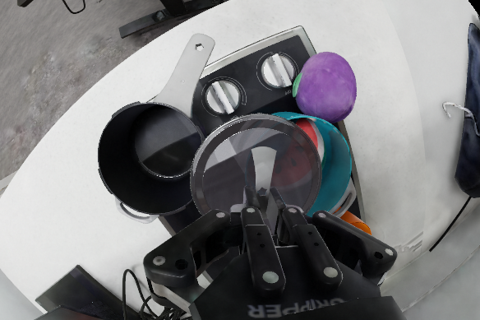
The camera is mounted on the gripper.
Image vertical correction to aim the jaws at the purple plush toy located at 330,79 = up
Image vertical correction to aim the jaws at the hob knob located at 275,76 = up
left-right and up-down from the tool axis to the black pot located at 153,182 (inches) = left by 4.7 / down by 1.1
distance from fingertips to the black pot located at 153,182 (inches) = 6.2
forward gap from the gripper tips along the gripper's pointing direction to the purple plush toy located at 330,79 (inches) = 2.2
